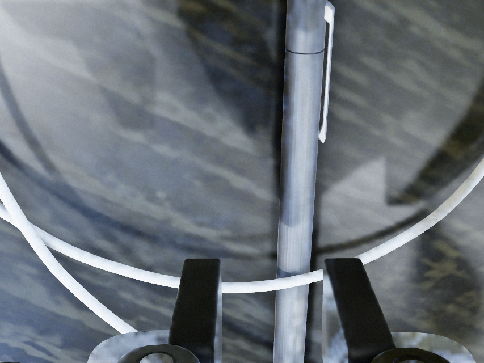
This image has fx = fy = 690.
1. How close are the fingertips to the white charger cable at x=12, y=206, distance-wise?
My estimate: 6.8 cm.
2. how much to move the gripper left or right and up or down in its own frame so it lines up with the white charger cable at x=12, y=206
To line the gripper up with the white charger cable at x=12, y=206 in its own frame, it should move 6.0 cm to the left and 1.2 cm up.
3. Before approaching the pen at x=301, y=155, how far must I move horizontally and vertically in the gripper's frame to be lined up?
The gripper should go 0.8 cm to the right and 2.3 cm up.
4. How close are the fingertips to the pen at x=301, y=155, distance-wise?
My estimate: 4.1 cm.
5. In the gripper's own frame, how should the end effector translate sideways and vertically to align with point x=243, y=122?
The alignment correction needed for point x=243, y=122 in the end effector's frame is 0.6 cm to the left and 3.0 cm up.
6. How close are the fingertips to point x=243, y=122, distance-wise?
My estimate: 5.0 cm.
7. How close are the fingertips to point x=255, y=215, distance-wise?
My estimate: 4.6 cm.
